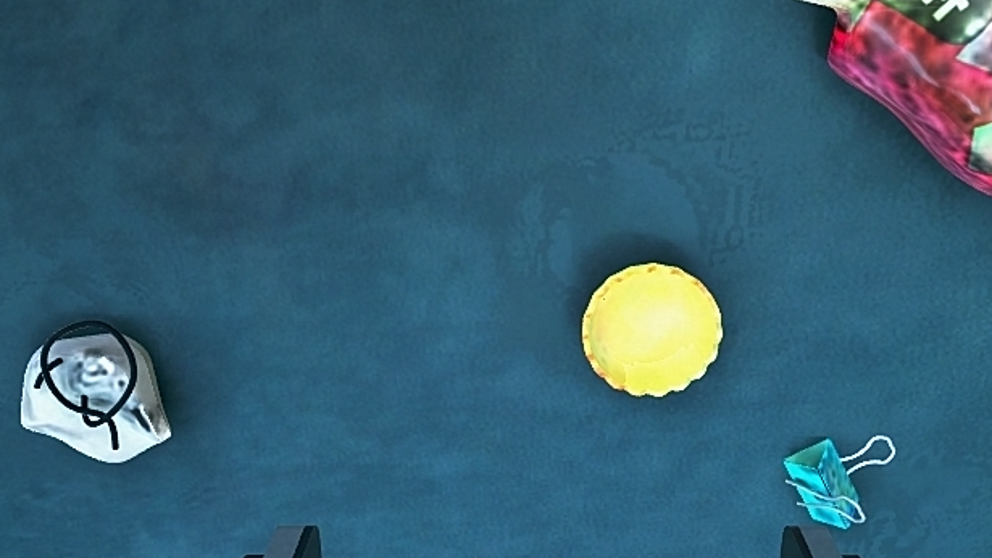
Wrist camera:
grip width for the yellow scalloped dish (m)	0.045
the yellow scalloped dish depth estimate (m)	0.321
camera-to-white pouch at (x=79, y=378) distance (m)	0.300
